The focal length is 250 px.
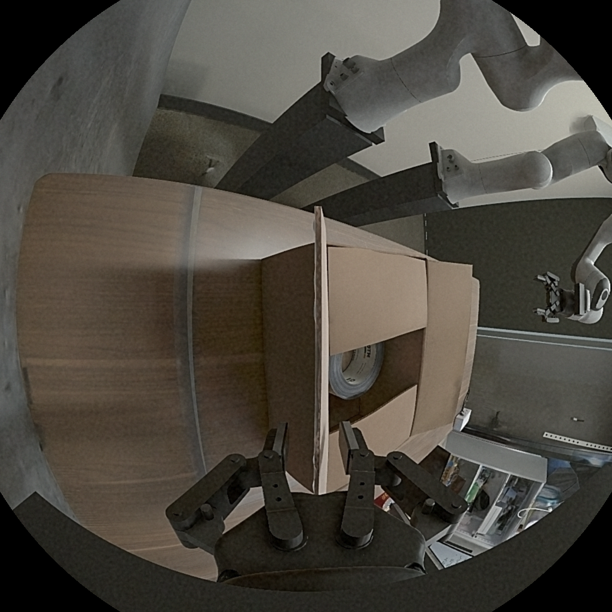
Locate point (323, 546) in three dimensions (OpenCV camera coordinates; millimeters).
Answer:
(7, 90, 61)

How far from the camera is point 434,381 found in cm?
36.5

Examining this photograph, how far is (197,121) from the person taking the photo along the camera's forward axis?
0.98m

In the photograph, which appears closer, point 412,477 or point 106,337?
point 412,477

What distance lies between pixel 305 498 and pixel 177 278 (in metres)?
0.26

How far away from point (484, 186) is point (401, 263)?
616mm

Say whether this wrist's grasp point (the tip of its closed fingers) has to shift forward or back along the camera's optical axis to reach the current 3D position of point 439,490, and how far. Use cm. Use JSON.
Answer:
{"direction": "back", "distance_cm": 7.8}

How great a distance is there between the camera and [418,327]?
0.33 m

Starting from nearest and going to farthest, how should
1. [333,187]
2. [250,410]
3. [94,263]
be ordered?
[94,263] < [250,410] < [333,187]

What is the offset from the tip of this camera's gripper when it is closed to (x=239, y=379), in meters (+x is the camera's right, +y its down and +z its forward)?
(-0.096, 0.006, 0.155)

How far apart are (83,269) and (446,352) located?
524 millimetres

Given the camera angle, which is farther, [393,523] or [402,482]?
[402,482]

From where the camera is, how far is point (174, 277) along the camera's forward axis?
0.26 m

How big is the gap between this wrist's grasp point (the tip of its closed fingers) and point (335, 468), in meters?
0.15

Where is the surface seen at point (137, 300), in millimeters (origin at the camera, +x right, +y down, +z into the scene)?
(-190, -6, 232)

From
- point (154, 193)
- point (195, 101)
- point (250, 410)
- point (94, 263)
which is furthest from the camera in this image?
point (195, 101)

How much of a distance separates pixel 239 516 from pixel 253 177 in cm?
83.3

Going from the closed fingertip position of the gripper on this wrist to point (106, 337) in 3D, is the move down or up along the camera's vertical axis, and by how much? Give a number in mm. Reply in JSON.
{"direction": "up", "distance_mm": 59}

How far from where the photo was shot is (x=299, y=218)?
359 millimetres

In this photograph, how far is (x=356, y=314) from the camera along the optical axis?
9.90 inches

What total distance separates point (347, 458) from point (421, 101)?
21.29 inches

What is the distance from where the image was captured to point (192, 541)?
0.208 feet

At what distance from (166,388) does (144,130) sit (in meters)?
1.15

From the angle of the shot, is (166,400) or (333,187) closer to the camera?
(166,400)

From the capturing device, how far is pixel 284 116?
51.1 centimetres

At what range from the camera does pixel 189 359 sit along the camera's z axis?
0.896 feet

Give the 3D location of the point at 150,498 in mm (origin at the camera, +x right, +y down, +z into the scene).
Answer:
(-222, 276, 227)
